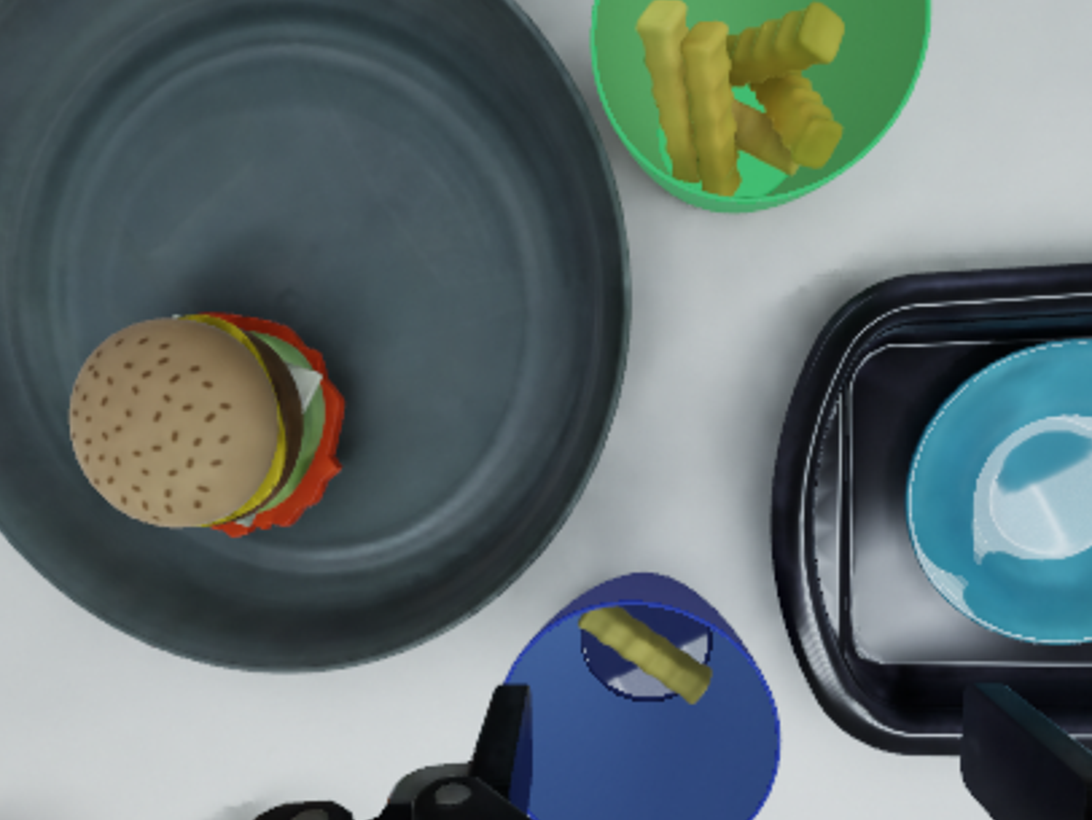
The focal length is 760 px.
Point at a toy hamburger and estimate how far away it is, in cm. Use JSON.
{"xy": [170, 399], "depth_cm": 22.1}
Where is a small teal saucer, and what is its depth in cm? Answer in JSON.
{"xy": [1053, 496], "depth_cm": 25.2}
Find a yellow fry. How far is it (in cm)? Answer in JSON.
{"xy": [622, 633], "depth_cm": 26.7}
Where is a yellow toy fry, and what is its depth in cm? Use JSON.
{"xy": [716, 133], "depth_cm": 22.5}
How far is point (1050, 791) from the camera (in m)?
0.121
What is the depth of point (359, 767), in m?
0.307
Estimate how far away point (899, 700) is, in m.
0.256
